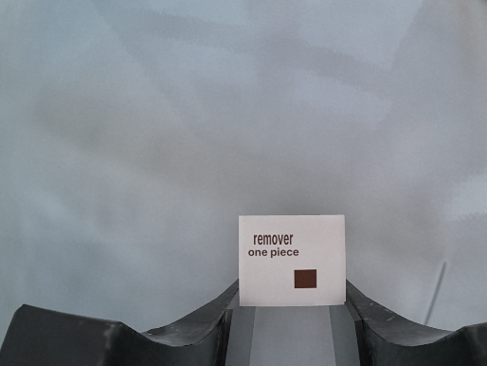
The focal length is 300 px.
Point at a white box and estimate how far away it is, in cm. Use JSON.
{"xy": [301, 254], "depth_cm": 10.2}
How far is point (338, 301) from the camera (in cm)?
9.9
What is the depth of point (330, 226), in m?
0.103
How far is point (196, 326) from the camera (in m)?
0.077
